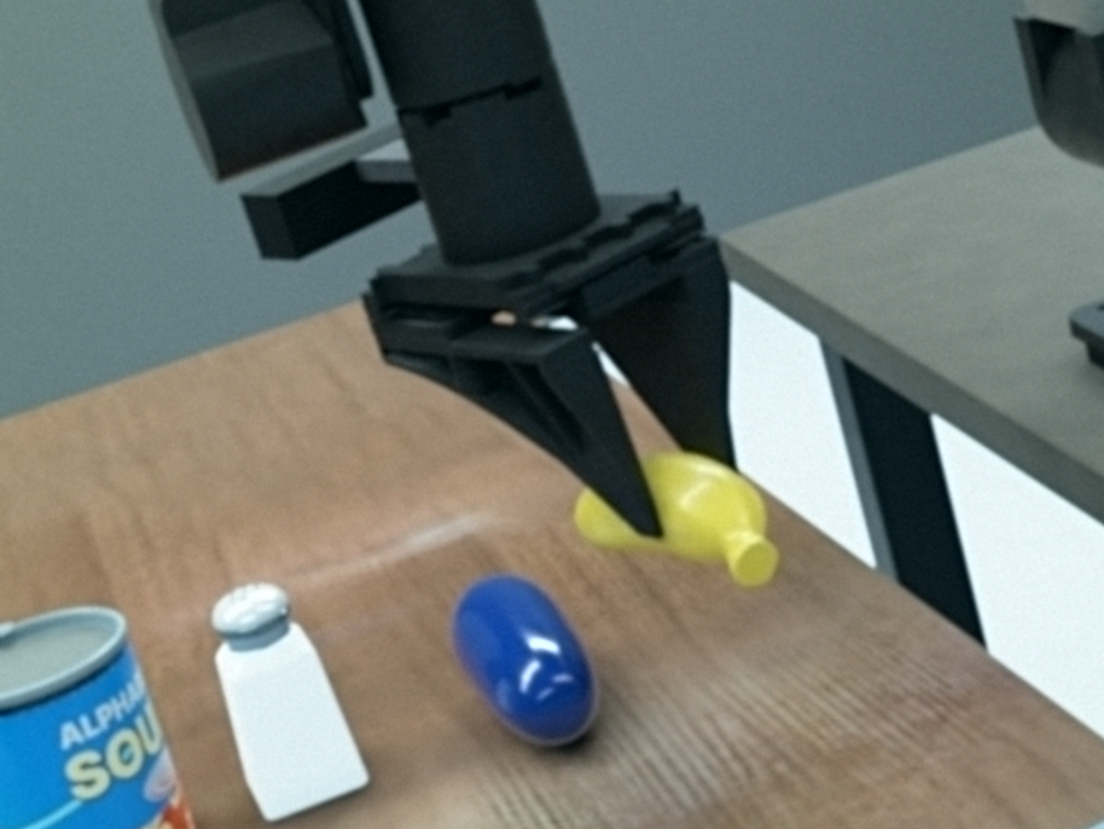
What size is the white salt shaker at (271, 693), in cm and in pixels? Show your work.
Physical size ≈ 7.9 cm
Edges: (229, 593), (317, 802)
Apparent size = √((317 − 229)² + (802 − 593)²) = 227 px
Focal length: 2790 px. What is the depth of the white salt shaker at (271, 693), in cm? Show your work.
Distance from the camera = focal length × physical size / apparent size = 2790 × 7.9 / 227 = 97.1 cm
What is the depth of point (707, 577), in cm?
106.4
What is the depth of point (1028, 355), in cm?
115.2
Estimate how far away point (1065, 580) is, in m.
2.801
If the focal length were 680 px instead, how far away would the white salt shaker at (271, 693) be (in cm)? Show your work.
Distance from the camera = focal length × physical size / apparent size = 680 × 7.9 / 227 = 23.7 cm
